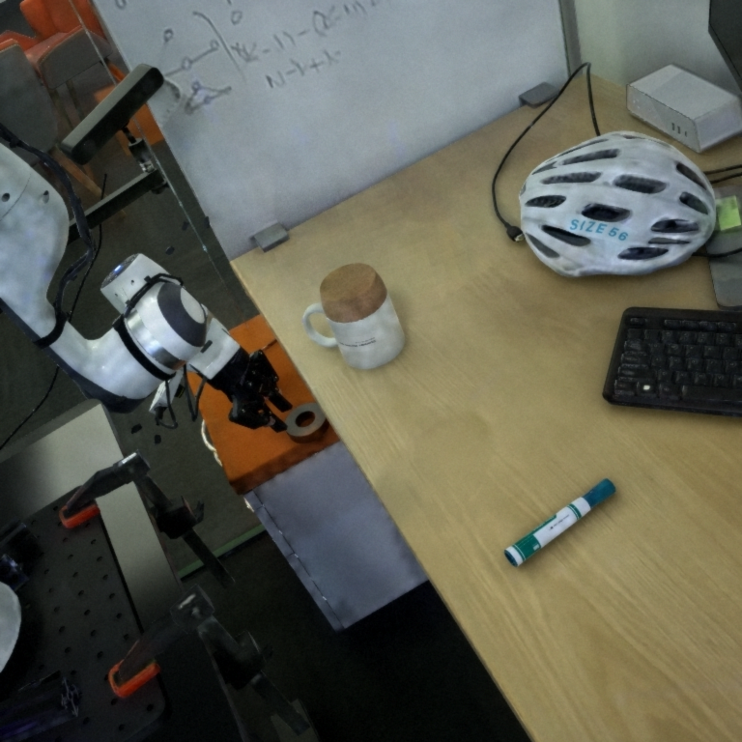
Operator: Give your best guess for how wide the white bike helmet is.
Robot: 239 millimeters
Operator: which is deeper the white box or the black keyboard
Robot: the white box
Operator: Which sits closer to the camera, the green marker located at (576, 507) or the black cable located at (517, 235), in this frame?
Robot: the green marker
Operator: Estimate depth: the white cup.
Robot: 986 millimeters
